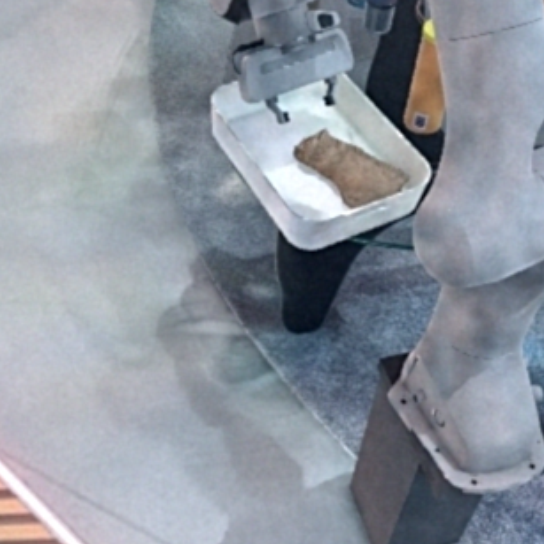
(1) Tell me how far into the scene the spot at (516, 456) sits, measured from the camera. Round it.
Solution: about 1.0 m
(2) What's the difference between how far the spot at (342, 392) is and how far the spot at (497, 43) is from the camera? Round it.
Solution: about 0.8 m
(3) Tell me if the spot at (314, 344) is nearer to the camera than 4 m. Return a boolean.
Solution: true
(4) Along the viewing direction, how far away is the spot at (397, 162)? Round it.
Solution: about 1.4 m
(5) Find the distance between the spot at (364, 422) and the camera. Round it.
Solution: about 1.6 m
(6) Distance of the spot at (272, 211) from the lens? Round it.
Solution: about 1.3 m
